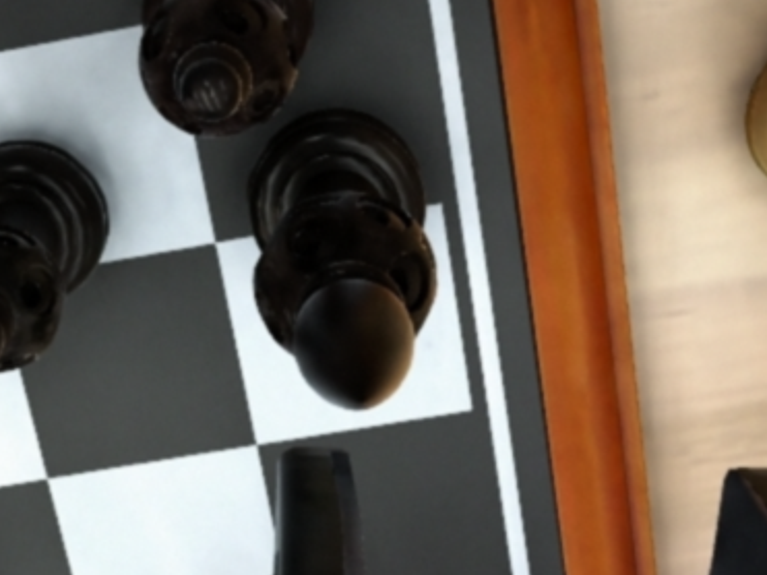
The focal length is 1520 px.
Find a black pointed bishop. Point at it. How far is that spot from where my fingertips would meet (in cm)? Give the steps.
Where the fingertips would meet: pixel (525, 528), depth ≈ 16.5 cm
Black pointed bishop: pixel (311, 232), depth ≈ 21.2 cm
Forward = object depth - fingertip depth = 21.2 - 16.5 = 4.7 cm
Right of the fingertips ≈ -2.1 cm
Down from the fingertips ≈ -3.5 cm
Total distance = √(forward² + right² + down²) = √(4.7² + (-2.1)² + (-3.5)²) = 6.2 cm
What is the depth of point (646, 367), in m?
0.29
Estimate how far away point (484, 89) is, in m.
0.26
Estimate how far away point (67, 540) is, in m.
0.29
